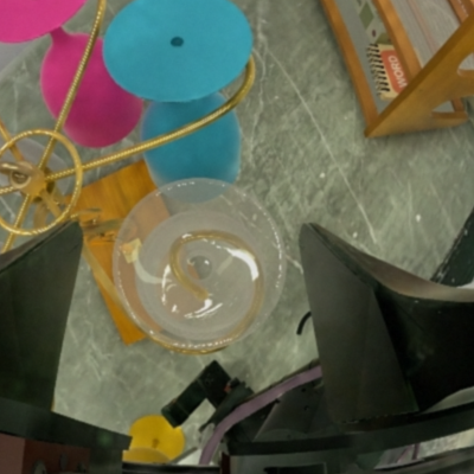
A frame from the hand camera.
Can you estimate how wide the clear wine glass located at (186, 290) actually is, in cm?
Approximately 6.9cm.

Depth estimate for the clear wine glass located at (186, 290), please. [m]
Approximately 0.148m.

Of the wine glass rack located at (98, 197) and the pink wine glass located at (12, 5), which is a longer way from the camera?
The wine glass rack.

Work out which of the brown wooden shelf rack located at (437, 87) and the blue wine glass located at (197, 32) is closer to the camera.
The blue wine glass.

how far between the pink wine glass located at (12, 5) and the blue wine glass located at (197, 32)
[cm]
Approximately 11.5cm.

